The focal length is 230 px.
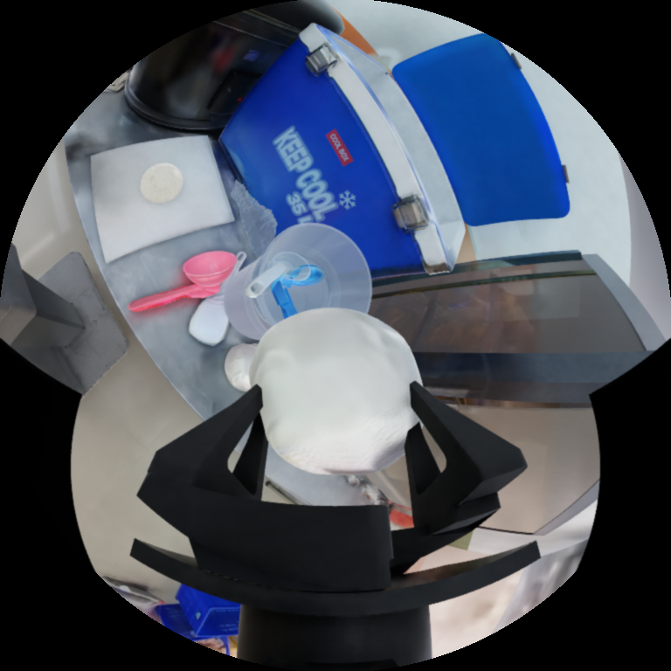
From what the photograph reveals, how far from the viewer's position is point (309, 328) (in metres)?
0.104

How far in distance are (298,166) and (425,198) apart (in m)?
0.223

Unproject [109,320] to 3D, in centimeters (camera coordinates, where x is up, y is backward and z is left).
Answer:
(5.9, -59.3, 86.9)

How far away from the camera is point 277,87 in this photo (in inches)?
8.93

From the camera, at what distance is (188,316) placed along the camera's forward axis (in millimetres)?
360

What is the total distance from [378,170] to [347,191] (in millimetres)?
65

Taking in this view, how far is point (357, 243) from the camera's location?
37.9cm

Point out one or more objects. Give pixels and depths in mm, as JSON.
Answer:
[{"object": "wrapped rice ball", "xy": [339, 361], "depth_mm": 97}, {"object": "pink scoop", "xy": [217, 268], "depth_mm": 390}, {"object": "white rice paddle", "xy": [204, 317], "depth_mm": 379}, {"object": "crumpled plastic bag", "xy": [259, 241], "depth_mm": 439}, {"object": "white square sheet", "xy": [116, 195], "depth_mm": 228}, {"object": "white scoop", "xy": [263, 280], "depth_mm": 247}]

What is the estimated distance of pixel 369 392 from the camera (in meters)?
0.094

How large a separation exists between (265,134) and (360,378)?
1.530 feet

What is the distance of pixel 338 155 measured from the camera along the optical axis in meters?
0.285

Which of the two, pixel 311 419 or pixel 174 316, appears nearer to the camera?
pixel 311 419

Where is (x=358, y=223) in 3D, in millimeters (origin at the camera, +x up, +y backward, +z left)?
(185, -351, -38)

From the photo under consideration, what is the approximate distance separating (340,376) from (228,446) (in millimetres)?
52

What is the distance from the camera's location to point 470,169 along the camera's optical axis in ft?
1.295

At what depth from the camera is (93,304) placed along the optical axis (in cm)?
53.4

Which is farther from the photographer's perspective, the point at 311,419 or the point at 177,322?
the point at 177,322

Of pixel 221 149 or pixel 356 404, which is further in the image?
pixel 221 149
